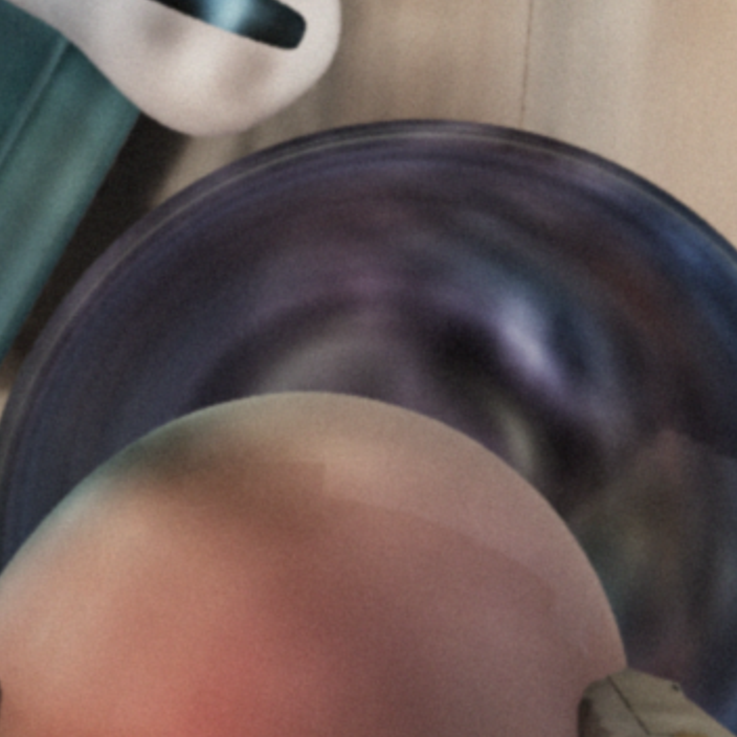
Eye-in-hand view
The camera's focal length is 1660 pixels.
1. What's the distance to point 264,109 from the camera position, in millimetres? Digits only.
259
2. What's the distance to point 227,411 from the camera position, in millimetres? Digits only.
193
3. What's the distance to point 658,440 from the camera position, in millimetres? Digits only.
328
